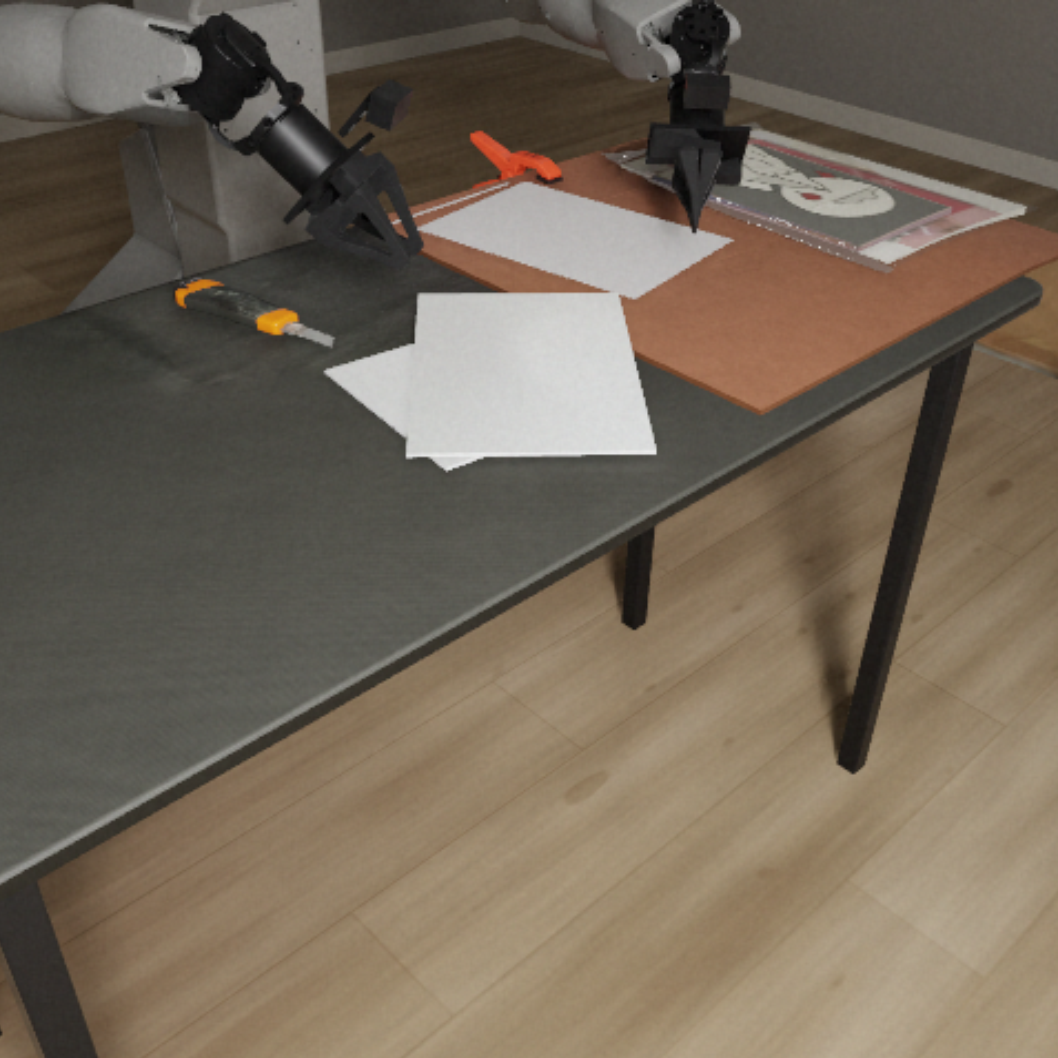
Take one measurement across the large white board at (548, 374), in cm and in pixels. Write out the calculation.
Actual size: about 20.1 cm
Edges: (412, 374), (638, 374)
Size in the image = 638 - 412 = 226 px
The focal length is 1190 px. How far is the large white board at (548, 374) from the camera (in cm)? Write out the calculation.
Distance from the camera = focal length * actual size / size in the image = 1190 * 20.1 / 226 = 105.8 cm
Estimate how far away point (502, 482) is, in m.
0.932
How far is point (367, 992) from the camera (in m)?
1.353
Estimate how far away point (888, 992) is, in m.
1.369
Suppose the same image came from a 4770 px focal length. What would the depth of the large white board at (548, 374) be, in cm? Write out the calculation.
Distance from the camera = focal length * actual size / size in the image = 4770 * 20.1 / 226 = 424.2 cm
